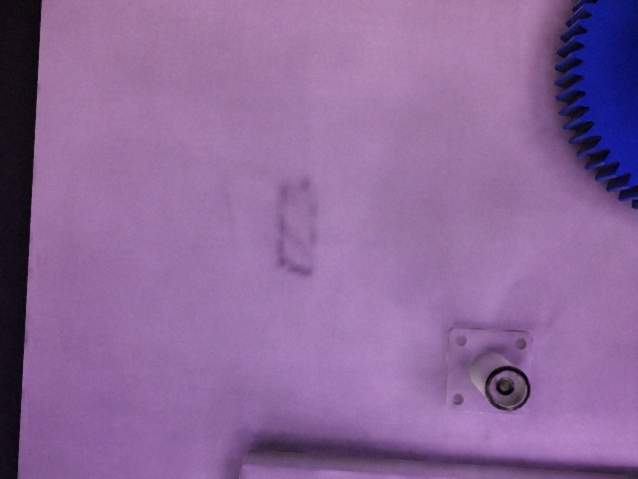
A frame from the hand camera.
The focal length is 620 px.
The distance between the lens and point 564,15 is 5.2 inches.
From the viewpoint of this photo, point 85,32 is 5.4 inches away.
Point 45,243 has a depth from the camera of 5.4 inches.
